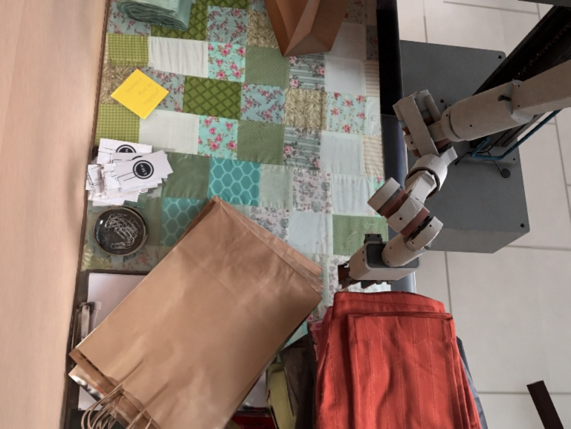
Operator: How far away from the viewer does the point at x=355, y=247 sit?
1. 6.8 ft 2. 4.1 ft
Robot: 2. 4.1 ft
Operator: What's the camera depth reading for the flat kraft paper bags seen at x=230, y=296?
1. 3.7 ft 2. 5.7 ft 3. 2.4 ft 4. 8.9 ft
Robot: 1. 3.7 ft
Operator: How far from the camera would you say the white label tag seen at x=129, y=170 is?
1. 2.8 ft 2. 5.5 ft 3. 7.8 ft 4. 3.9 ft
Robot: 4. 3.9 ft
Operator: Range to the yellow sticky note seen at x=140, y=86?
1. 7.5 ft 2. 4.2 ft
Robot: 2. 4.2 ft
